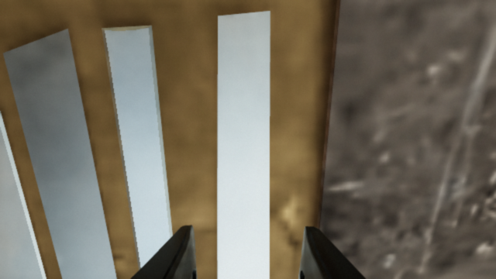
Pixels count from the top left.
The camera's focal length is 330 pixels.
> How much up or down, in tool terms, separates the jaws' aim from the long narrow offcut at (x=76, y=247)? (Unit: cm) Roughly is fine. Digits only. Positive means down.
+4
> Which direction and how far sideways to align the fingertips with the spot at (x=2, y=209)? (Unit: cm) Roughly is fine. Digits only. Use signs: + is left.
+10
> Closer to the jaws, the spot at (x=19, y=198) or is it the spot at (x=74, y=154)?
spot at (x=74, y=154)
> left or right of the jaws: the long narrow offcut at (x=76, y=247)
left
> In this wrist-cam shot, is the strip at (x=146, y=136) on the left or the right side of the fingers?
left
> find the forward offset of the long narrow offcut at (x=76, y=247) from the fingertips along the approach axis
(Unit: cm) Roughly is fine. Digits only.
3
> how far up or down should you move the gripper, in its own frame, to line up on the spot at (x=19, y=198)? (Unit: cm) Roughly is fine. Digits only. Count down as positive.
+1
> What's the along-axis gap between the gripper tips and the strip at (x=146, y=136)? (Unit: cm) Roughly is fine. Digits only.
4
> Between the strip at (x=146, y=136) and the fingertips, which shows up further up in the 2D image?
the strip at (x=146, y=136)
